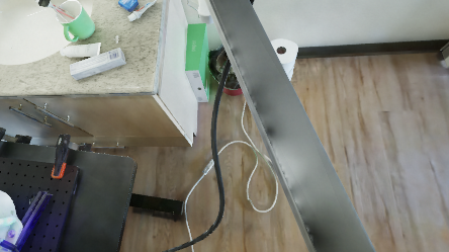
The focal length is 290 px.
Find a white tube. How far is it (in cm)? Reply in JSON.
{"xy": [74, 51], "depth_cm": 78.1}
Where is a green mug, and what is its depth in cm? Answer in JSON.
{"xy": [79, 25], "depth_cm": 76.8}
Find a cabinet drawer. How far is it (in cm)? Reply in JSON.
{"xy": [114, 143], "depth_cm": 141.7}
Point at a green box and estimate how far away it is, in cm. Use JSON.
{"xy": [199, 56], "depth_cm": 125.3}
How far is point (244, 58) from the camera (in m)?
0.137
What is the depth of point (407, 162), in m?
1.321
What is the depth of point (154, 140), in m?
1.320
